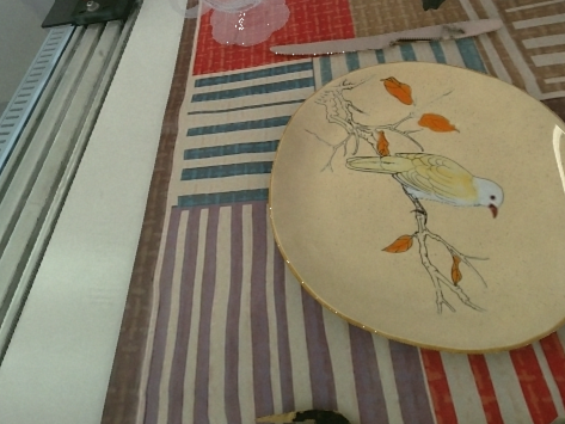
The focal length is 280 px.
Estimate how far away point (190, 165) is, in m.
0.251
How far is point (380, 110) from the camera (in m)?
0.227
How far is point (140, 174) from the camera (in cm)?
26.0
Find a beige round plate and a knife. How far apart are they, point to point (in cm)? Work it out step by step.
Beige round plate: pixel (411, 233), depth ≈ 18.5 cm
Knife: pixel (401, 37), depth ≈ 26.7 cm
Offset in the image plane ≈ 17.2 cm
Depth offset = 26.7 − 18.5 = 8.2 cm
Total distance = √(offset in the image plane² + depth offset²) = √(17.2² + 8.2²) = 19.1 cm
